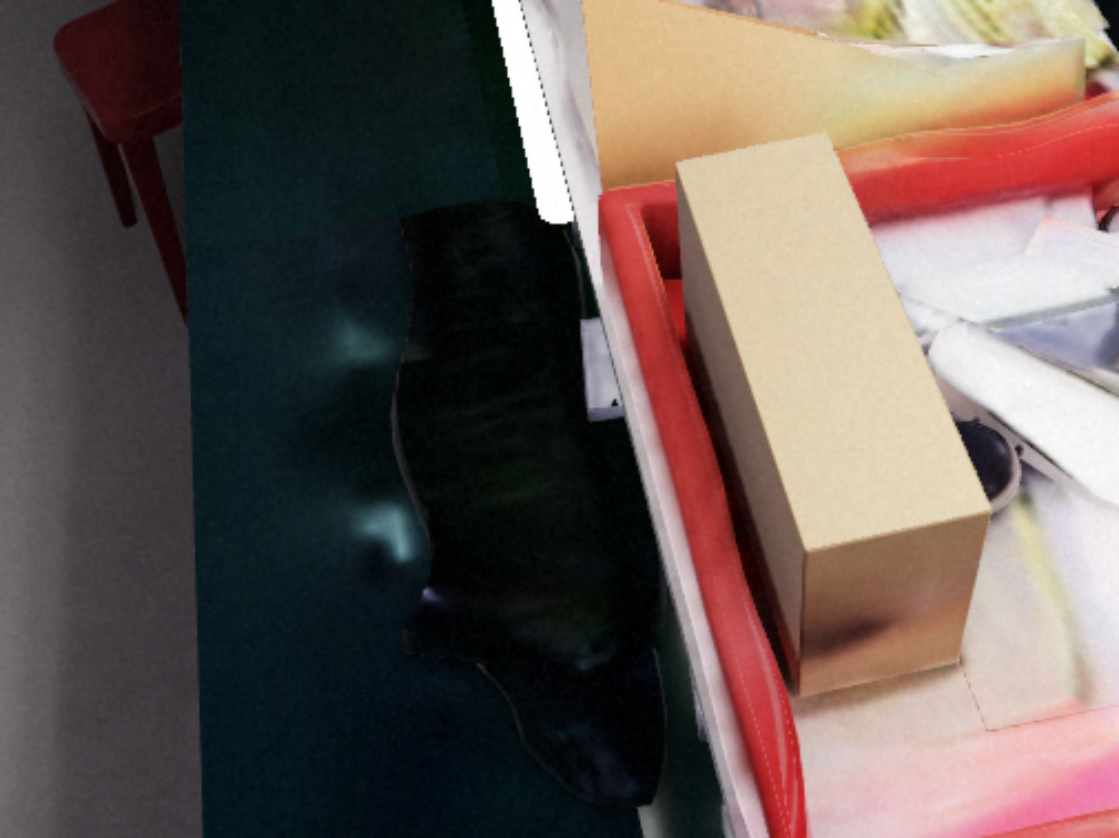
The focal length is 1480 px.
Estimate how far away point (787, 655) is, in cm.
59.0
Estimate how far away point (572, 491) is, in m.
1.38
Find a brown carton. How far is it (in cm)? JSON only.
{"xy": [905, 511], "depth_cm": 50.4}
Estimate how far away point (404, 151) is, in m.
1.72
